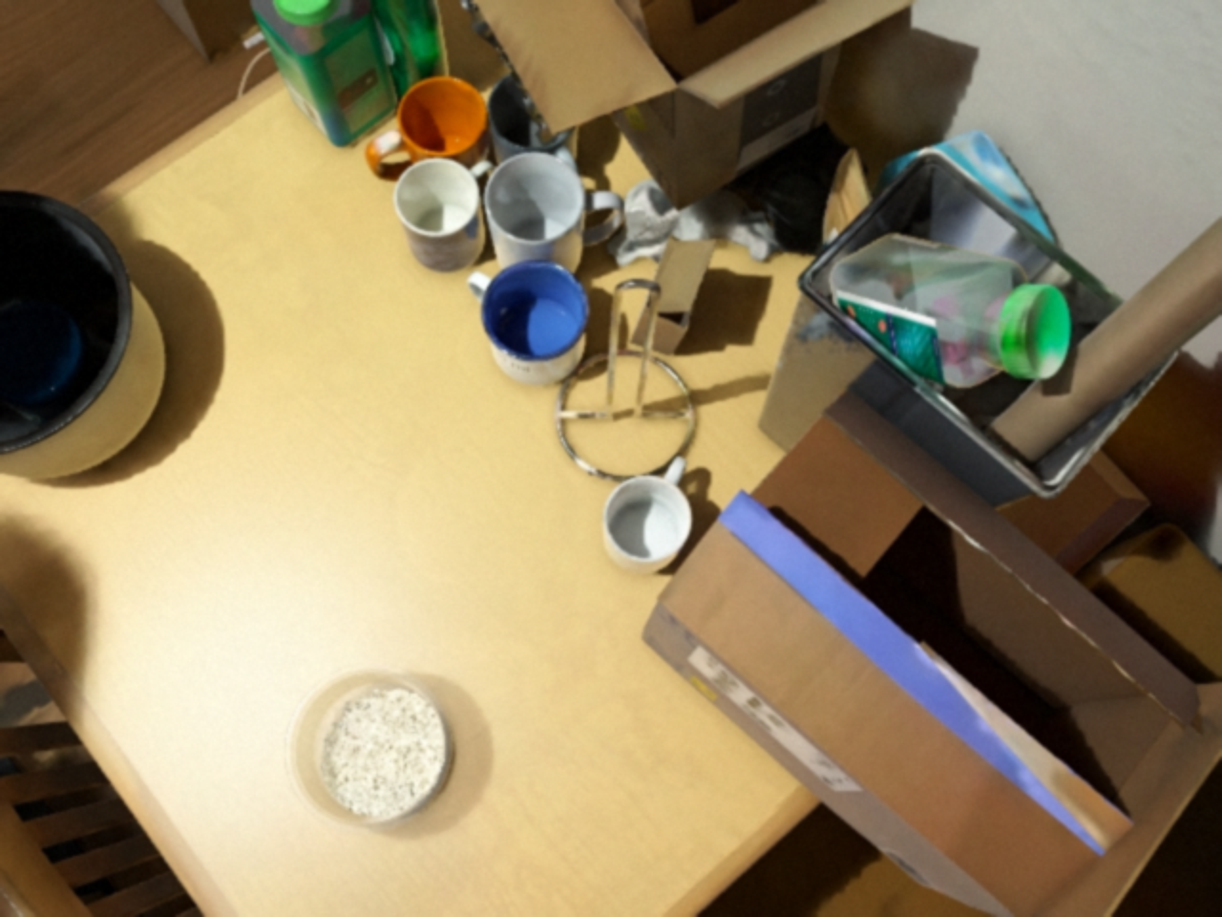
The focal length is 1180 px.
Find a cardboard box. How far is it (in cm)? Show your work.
Position in the image: (904, 640)
Edges: (723, 510), (1154, 849)
Size in the image = √((1154 − 723)² + (849 − 510)²) = 548 px
Real size ≈ 33.5 cm
Distance = focal length × real size / size in the image = 1180 × 33.5 / 548 = 72.1 cm
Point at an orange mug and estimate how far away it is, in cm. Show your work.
Position in the image: (434, 132)
Edges: (381, 134), (488, 117)
Size in the image = √((488 − 381)² + (134 − 117)²) = 108 px
Real size ≈ 10.1 cm
Distance = focal length × real size / size in the image = 1180 × 10.1 / 108 = 110.4 cm
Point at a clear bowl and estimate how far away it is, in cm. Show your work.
Position in the image: (308, 784)
Edges: (368, 663), (368, 834)
Size in the image = 834 − 663 = 171 px
Real size ≈ 13.8 cm
Distance = focal length × real size / size in the image = 1180 × 13.8 / 171 = 95.2 cm
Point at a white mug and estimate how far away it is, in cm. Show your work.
Position in the image: (518, 323)
Edges: (517, 262), (560, 379)
Size in the image = √((560 − 517)² + (379 − 262)²) = 125 px
Real size ≈ 12.1 cm
Distance = focal length × real size / size in the image = 1180 × 12.1 / 125 = 114.2 cm
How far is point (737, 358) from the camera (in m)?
1.158
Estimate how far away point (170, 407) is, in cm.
112.7
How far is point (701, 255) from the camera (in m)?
1.038
